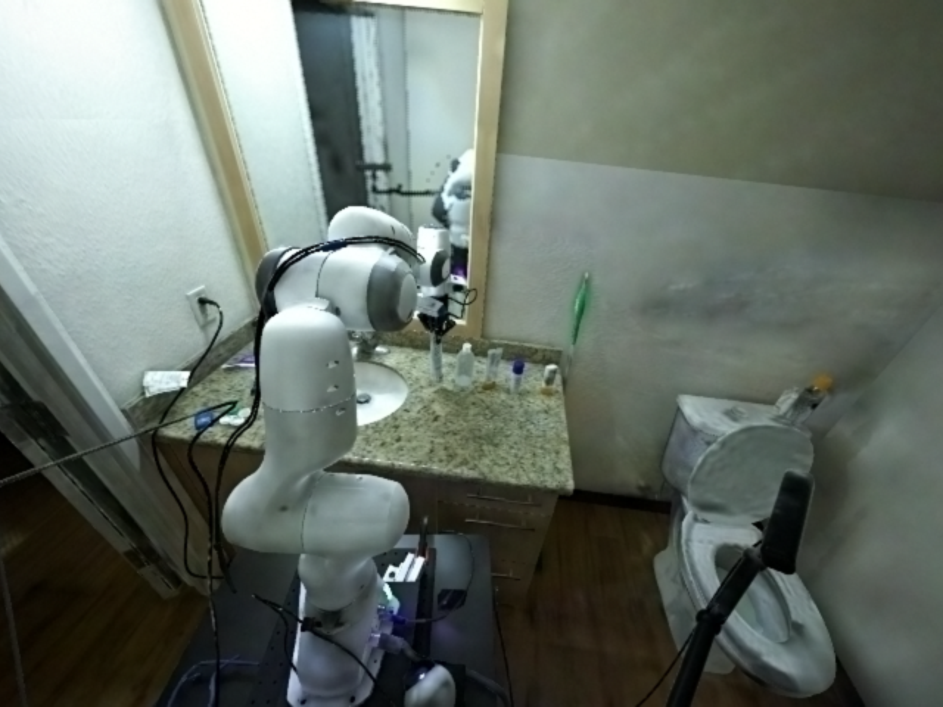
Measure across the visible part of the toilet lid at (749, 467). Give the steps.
Actual size ≈ 46.2 cm
Edges: (705, 519), (787, 425)
Size in pixels = √((787 − 705)² + (519 − 425)²) = 125 px
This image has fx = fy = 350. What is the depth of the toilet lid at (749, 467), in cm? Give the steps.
Distance = focal length × actual size / size in pixels = 350 × 46.2 / 125 = 129.4 cm
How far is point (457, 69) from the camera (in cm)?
90.9
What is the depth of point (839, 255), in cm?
107.0
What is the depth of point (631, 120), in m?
0.934
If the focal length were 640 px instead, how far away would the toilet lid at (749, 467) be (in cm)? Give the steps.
Distance = focal length × actual size / size in pixels = 640 × 46.2 / 125 = 236.5 cm
